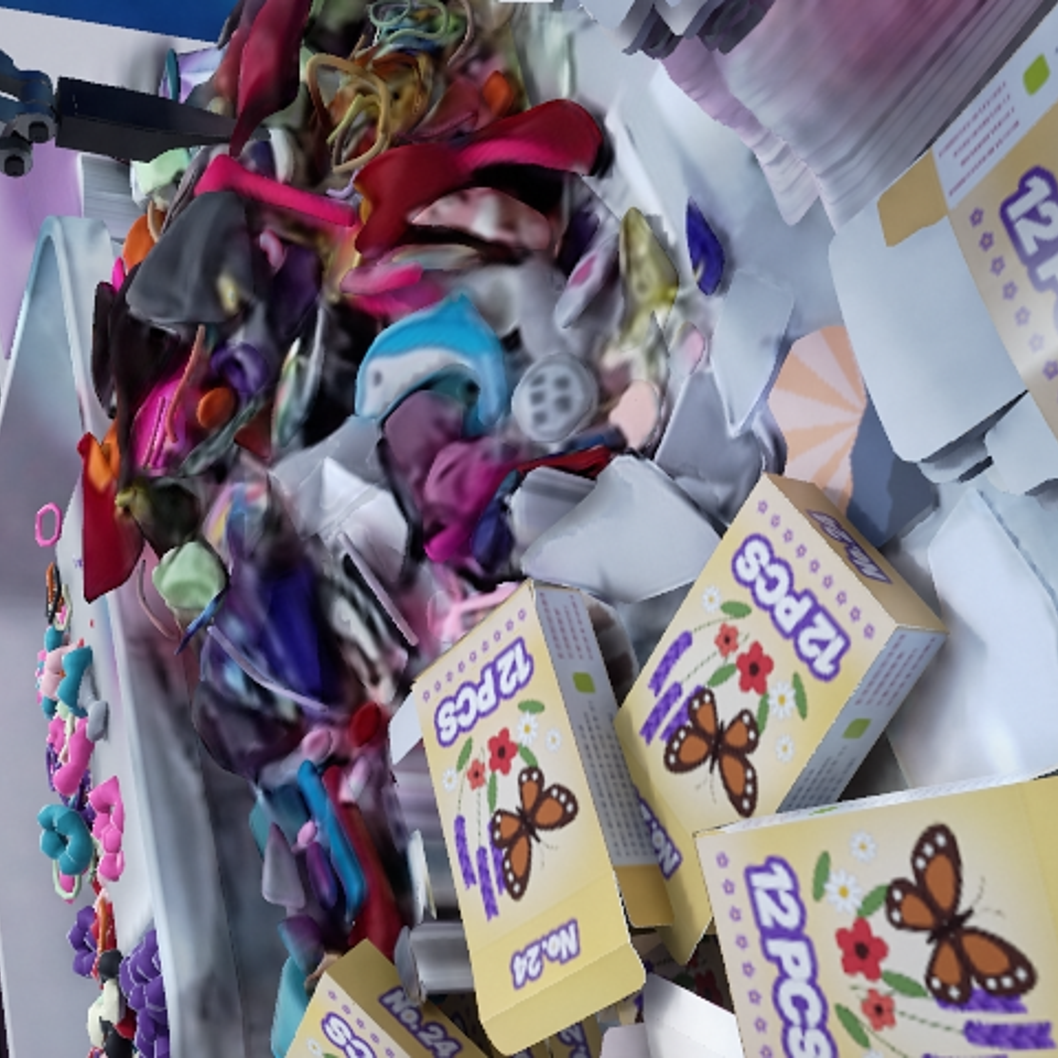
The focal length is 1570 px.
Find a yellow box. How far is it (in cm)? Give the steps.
Location: (527, 851)
Edges: (488, 612), (589, 1015)
Span in pixels = √((589 − 488)² + (1015 − 612)²) = 415 px
True span ≈ 12.0 cm
Depth = focal length × true span ÷ span in pixels = 1570 × 12.0 ÷ 415 = 45.4 cm
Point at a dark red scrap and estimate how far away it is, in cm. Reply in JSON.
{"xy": [276, 93], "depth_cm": 43.5}
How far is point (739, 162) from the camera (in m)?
0.462
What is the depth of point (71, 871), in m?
0.937
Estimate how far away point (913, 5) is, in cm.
37.0
